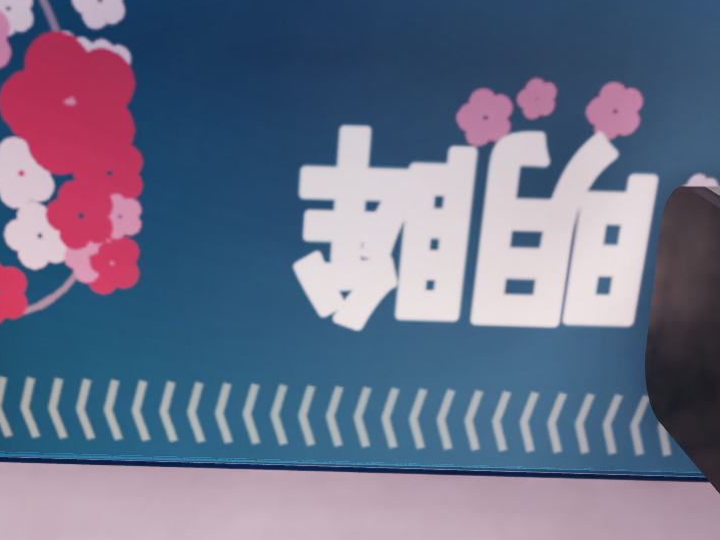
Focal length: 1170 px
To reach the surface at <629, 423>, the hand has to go right.
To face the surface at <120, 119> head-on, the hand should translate 18 mm to the left and 13 mm up.
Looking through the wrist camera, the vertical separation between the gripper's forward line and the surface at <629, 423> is 22 mm down.
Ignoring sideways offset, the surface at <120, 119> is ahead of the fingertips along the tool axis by 16 mm.
